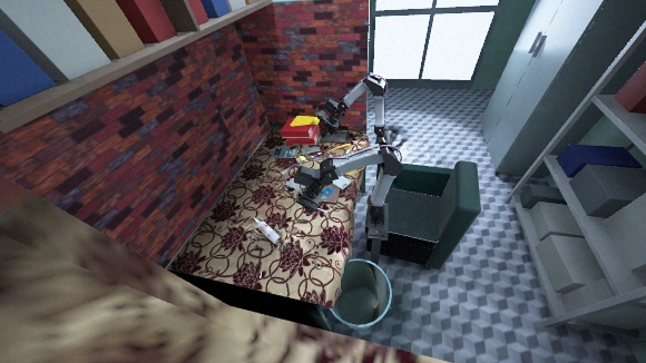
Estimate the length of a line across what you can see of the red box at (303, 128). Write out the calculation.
Actual size ≈ 23.9 cm
Endpoints: (282, 128), (316, 128)
Size in pixels = 316 - 282 = 34 px
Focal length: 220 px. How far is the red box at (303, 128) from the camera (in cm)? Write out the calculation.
Depth = focal length * actual size / size in pixels = 220 * 23.9 / 34 = 154.6 cm
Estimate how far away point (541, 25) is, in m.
1.699
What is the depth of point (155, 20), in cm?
67.9
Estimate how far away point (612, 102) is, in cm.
115.4
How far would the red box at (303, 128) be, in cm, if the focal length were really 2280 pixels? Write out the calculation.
Depth = focal length * actual size / size in pixels = 2280 * 23.9 / 34 = 1602.7 cm
